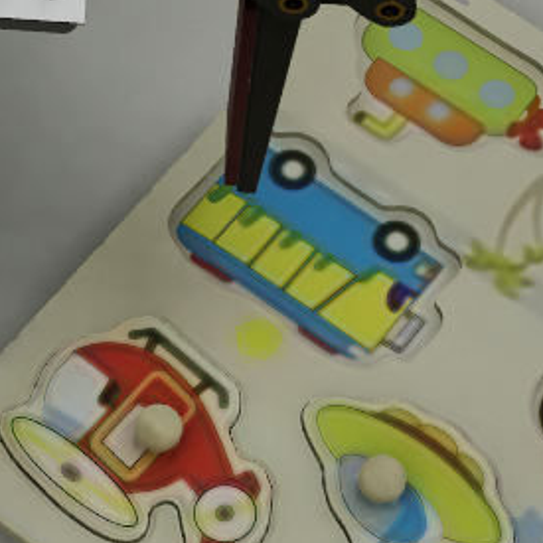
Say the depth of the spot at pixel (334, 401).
I'd estimate 0.600 m.
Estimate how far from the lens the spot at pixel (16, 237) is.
The depth is 0.628 m.
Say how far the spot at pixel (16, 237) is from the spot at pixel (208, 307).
0.061 m or so.
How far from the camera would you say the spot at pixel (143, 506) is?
Close to 0.580 m.
